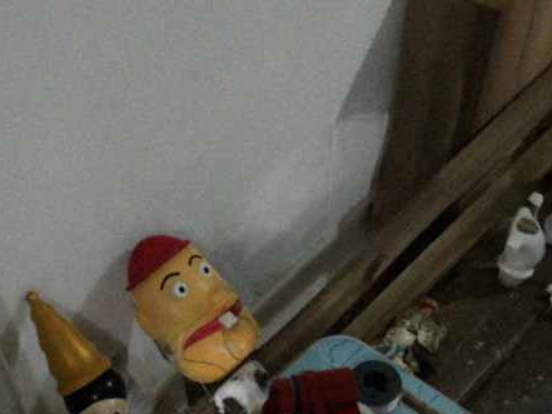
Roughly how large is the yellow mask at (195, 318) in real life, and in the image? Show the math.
Real size ≈ 25.2 cm
Edge pixels: (134, 248), (237, 365)
Apparent size = √((237 - 134)² + (365 - 248)²) = 156 px
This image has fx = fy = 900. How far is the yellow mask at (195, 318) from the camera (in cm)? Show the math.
Depth = focal length × real size / apparent size = 900 × 25.2 / 156 = 145.4 cm
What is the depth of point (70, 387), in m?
1.314
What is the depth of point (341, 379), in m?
1.063
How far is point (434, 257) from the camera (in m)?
1.826
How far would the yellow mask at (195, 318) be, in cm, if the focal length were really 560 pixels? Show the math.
Depth = focal length × real size / apparent size = 560 × 25.2 / 156 = 90.5 cm
